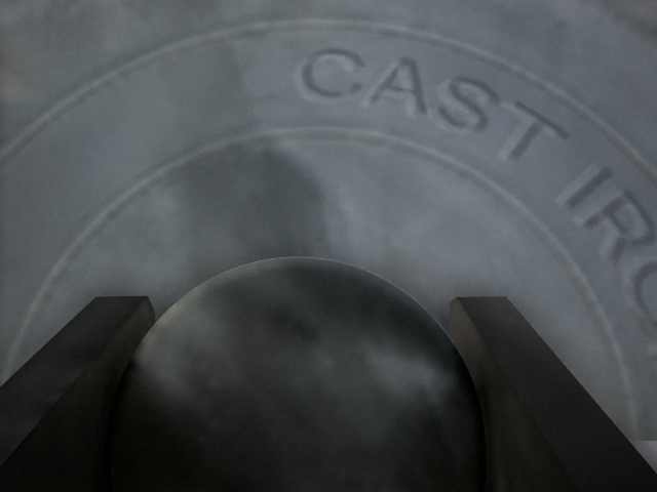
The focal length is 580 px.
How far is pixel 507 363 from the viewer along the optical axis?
0.176 feet

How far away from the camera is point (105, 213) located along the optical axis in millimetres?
104

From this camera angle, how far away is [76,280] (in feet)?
0.333

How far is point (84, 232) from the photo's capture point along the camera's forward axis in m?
0.103

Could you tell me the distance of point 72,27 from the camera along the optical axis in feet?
0.366

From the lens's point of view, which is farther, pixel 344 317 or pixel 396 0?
pixel 396 0

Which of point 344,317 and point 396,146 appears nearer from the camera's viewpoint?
point 344,317

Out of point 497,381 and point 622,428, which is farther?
point 622,428

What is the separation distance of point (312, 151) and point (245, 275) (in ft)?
0.162

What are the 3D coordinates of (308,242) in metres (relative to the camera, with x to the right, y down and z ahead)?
(-0.004, -0.001, 0.102)

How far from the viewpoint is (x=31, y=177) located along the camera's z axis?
0.106 metres

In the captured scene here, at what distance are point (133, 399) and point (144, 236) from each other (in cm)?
4.9

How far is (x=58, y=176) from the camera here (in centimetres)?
10.6

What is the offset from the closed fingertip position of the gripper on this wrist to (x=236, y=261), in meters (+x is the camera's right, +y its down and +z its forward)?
(-0.013, -0.013, 0.025)

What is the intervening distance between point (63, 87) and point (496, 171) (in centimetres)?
8.3

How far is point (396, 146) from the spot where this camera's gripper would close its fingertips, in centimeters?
4.8

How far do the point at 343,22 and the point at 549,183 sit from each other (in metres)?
0.050

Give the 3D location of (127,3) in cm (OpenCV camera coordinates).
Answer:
(-3.9, -4.7, 11.3)

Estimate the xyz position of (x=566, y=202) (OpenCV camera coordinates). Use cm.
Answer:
(4.2, -0.8, 10.2)

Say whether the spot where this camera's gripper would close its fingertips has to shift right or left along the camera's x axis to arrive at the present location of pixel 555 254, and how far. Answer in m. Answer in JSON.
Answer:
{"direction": "right", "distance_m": 0.043}

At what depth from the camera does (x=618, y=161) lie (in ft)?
0.341

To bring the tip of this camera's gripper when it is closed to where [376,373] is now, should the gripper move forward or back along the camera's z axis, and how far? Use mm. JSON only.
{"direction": "back", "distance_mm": 18}

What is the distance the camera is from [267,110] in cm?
10.8
